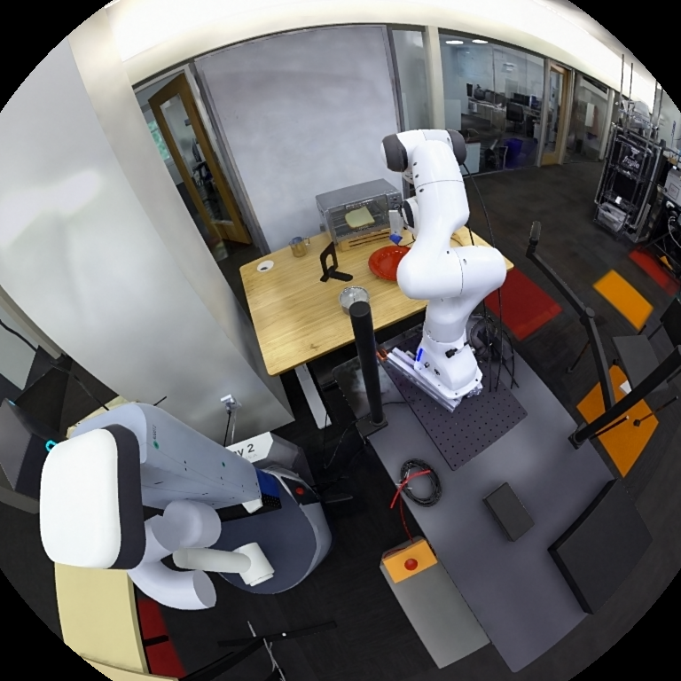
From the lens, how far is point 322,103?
111.4 centimetres

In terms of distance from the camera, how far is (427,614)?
59.4cm

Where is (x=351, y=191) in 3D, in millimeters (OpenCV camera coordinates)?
(55, -740, 1265)

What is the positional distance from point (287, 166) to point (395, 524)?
1.963m

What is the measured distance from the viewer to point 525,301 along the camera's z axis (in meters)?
1.867

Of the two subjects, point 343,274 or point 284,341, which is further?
point 343,274

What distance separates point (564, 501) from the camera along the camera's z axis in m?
0.543

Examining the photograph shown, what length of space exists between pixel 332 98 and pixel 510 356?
4.893ft

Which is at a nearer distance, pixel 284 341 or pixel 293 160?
pixel 284 341

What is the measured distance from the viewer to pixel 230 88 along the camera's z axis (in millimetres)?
889

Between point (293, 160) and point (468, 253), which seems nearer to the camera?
point (468, 253)

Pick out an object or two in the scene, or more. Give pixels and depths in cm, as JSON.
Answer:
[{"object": "black square slab", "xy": [597, 522], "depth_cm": 42.9}, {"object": "black bookend", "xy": [329, 251], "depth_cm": 118.1}, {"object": "slatted wooden board", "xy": [370, 240], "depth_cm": 135.9}, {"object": "grey mini oven", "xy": [336, 209], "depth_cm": 119.6}, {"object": "black rectangular box", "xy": [503, 497], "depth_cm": 58.1}]

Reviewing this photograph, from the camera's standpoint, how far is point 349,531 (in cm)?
120.7

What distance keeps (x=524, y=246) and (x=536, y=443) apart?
92.16 inches

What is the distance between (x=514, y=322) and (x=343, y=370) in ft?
4.956

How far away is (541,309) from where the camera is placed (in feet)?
5.889

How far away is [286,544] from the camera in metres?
0.931

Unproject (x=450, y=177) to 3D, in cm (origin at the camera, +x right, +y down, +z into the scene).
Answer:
(22.0, -32.7, 47.3)
